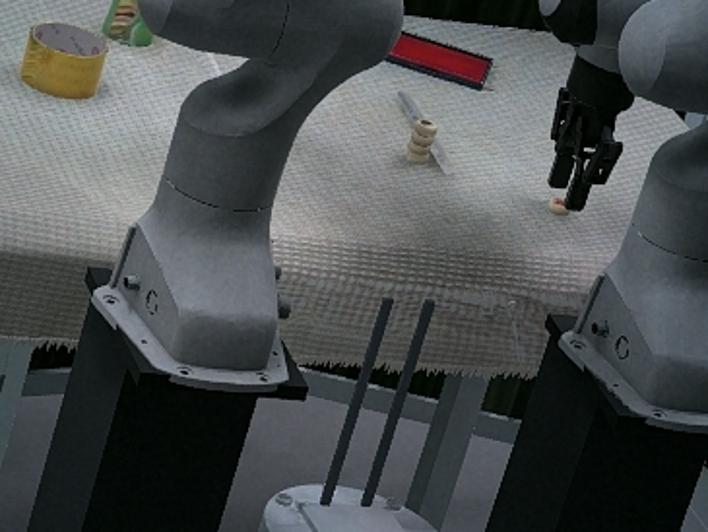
the depth at the yellow tape roll at pixel (59, 53)? I need it in centimeters. Roughly is fine. Number only.
419
From where this photo was taken, how far away is the spot at (216, 503)? I need it in centimeters. Roughly is fine. Number only.
386
How far apart are the spot at (97, 55) and the yellow tape roll at pixel (59, 53) in real space, point to point? I need it in centimeters. Roughly is fine. Number only.
5
In this picture, how far from the camera is the spot at (627, 367)? I need it in centimeters. Roughly is fine. Number only.
392
